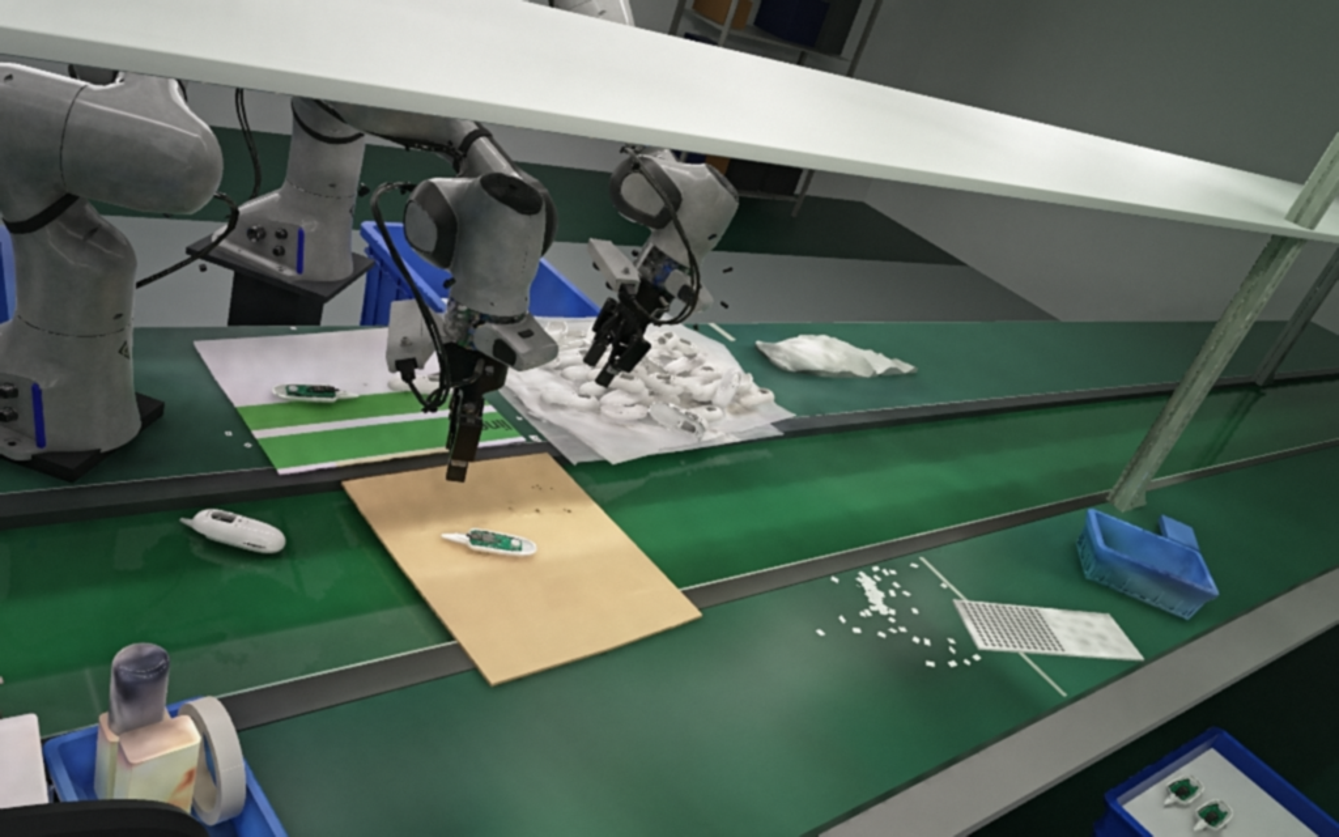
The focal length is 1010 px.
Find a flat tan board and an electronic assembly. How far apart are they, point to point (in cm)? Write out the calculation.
Flat tan board: pixel (598, 574), depth: about 122.6 cm
Electronic assembly: pixel (493, 542), depth: about 119.0 cm
Difference across the image: about 12.9 cm
Depth difference = 122.6 - 119.0 = 3.6 cm
Distance = sqrt(difference across the image^2 + depth difference^2) = sqrt(12.9^2 + 3.6^2) = 13.4 cm
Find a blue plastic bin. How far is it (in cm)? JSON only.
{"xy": [1169, 581], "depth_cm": 158.4}
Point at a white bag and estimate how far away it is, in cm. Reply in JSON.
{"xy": [832, 360], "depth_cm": 203.5}
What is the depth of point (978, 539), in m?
1.633
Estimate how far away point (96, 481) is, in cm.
109.6
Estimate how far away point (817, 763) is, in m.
1.079
